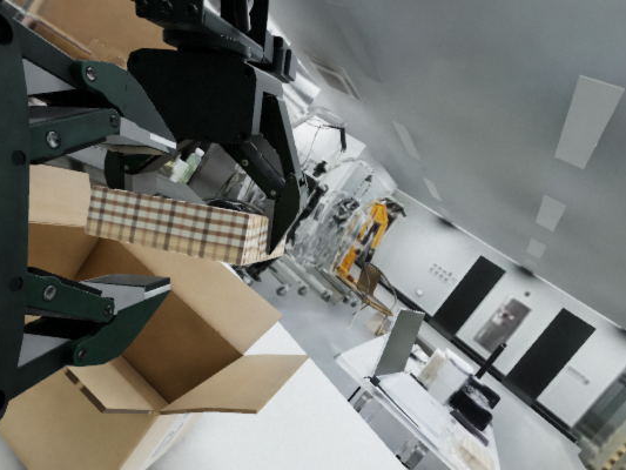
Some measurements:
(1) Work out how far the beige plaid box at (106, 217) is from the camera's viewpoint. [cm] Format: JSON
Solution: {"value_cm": 20.7}
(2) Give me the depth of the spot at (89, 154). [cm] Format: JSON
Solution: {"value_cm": 111.7}
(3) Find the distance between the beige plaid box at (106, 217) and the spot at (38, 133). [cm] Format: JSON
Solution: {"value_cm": 13.3}
